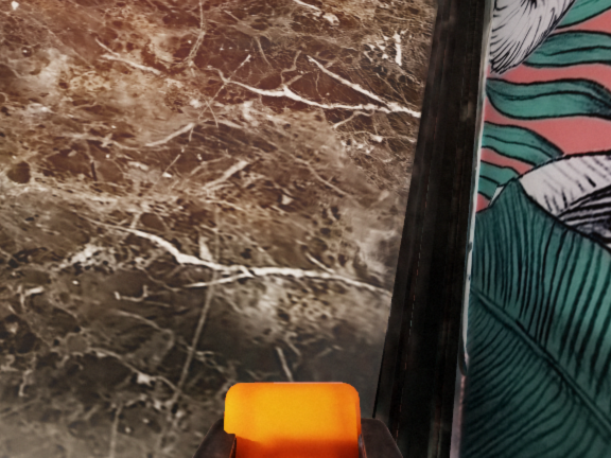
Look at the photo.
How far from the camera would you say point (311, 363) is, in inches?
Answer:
Around 12.4 in.
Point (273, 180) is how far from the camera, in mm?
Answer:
Around 357 mm.
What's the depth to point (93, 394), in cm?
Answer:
Around 27.7 cm.
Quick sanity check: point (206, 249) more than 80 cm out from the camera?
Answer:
No.
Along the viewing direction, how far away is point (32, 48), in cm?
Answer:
Around 35.0 cm.
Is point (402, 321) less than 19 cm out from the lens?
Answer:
No.
